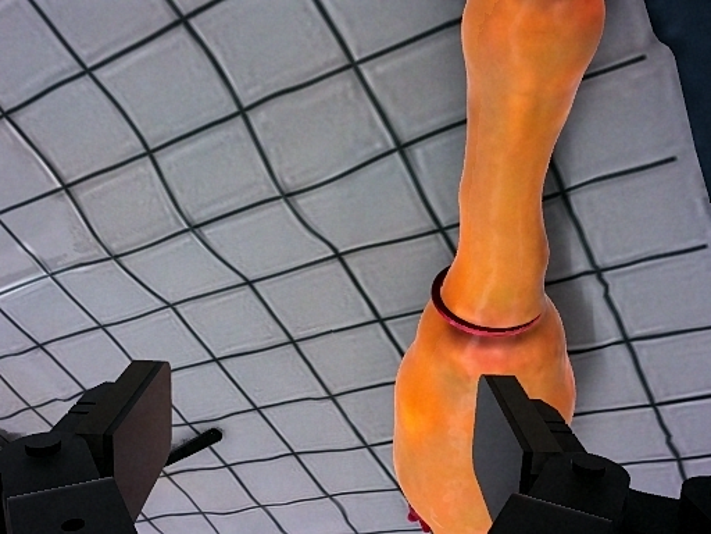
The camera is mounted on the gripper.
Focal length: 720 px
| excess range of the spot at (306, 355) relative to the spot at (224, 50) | 0.091 meters |
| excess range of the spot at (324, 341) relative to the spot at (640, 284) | 0.062 meters |
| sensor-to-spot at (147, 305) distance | 0.344 meters |
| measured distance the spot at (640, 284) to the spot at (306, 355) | 0.152 meters |
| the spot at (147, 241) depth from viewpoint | 0.308 meters |
